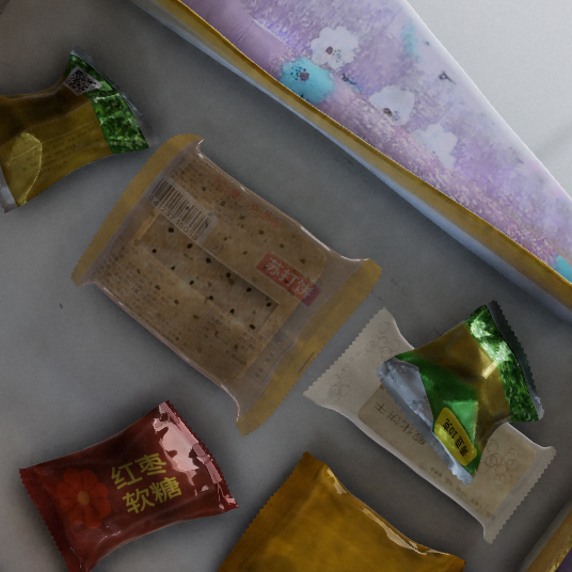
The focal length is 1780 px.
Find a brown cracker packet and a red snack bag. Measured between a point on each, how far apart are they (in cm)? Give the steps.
Brown cracker packet: pixel (207, 286), depth ≈ 70.1 cm
Red snack bag: pixel (148, 460), depth ≈ 68.0 cm
Gap in the image plane ≈ 6.9 cm
Depth gap = 70.1 - 68.0 = 2.1 cm
Distance = sqrt(gap in the image plane^2 + depth gap^2) = sqrt(6.9^2 + 2.1^2) = 7.2 cm
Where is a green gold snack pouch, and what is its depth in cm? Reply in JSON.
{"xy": [59, 143], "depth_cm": 71.5}
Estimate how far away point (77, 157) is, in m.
0.719
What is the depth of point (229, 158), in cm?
73.3
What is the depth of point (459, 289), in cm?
71.6
